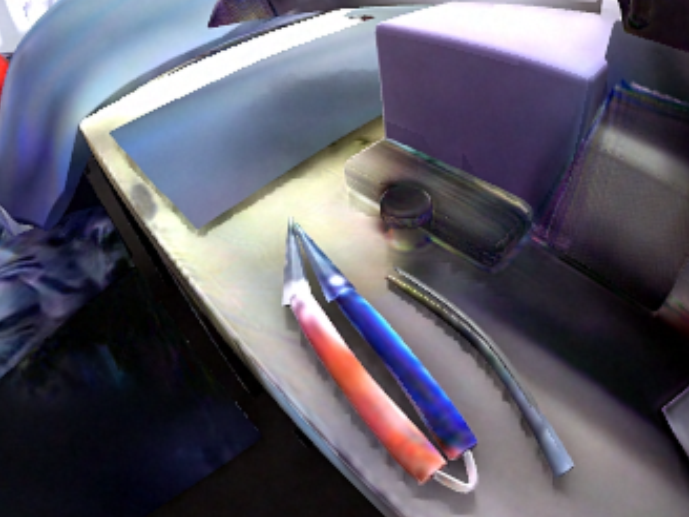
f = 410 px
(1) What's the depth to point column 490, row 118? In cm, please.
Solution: 15.5 centimeters
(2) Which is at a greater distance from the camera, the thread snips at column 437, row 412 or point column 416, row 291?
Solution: point column 416, row 291
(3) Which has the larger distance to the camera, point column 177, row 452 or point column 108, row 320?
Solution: point column 177, row 452
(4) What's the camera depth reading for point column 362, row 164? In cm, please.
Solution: 19.7 centimeters
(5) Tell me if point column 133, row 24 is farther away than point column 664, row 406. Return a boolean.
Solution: true
